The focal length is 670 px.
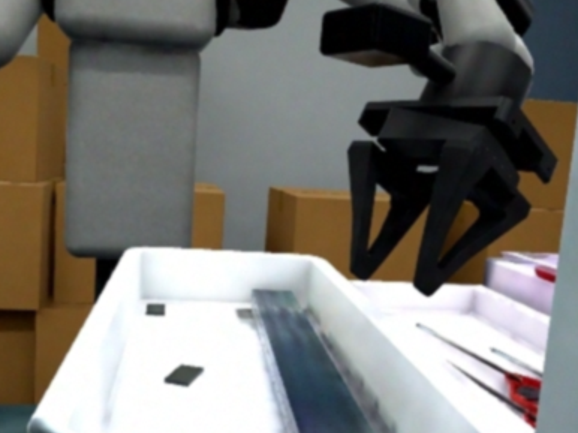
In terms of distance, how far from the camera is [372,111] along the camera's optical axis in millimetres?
413

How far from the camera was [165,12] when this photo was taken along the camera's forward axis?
0.814m

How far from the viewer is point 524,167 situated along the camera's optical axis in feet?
1.283

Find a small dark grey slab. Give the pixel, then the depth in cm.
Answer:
(180, 373), 39.4 cm

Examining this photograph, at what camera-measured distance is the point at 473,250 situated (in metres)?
0.370

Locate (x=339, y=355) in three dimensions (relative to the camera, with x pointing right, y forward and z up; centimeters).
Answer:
(3.4, 45.4, -9.5)

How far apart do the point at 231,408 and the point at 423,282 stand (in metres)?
0.123

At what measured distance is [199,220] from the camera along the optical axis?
2.259 m

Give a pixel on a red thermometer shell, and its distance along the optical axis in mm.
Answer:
(520,381), 424 mm

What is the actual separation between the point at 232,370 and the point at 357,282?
20.9cm

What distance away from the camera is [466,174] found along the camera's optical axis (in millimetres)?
343

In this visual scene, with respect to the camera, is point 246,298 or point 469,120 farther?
point 246,298

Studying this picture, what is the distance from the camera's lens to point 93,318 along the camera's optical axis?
342 millimetres

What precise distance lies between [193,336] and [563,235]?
0.336m

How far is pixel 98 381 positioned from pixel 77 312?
1959 mm

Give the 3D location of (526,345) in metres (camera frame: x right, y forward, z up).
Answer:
(0.184, 0.526, -0.100)

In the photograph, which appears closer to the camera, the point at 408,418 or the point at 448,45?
the point at 408,418

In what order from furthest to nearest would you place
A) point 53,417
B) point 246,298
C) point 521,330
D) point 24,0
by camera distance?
point 24,0 → point 246,298 → point 521,330 → point 53,417

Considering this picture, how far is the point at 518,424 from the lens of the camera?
305 mm
